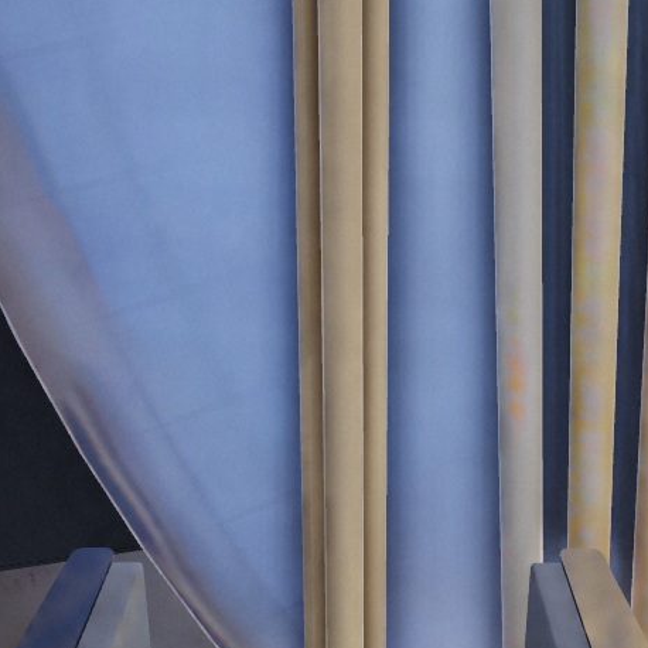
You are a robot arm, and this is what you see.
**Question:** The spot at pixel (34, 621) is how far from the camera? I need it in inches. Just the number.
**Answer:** 3.5

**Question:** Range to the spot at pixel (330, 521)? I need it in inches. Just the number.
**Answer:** 8.3

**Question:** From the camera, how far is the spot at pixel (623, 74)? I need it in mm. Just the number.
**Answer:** 181

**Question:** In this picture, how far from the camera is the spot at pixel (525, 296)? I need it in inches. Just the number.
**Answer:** 7.7

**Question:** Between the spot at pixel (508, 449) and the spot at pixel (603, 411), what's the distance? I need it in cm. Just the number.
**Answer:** 2.2

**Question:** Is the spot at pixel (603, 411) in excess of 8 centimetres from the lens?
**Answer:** Yes.

